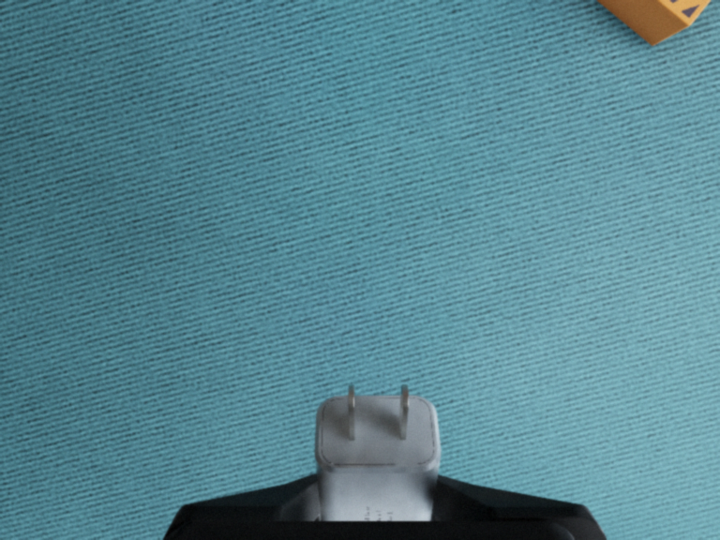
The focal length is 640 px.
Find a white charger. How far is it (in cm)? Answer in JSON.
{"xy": [373, 464], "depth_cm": 15.5}
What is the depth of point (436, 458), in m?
0.16
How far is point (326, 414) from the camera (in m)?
0.17
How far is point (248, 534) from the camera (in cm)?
10.7
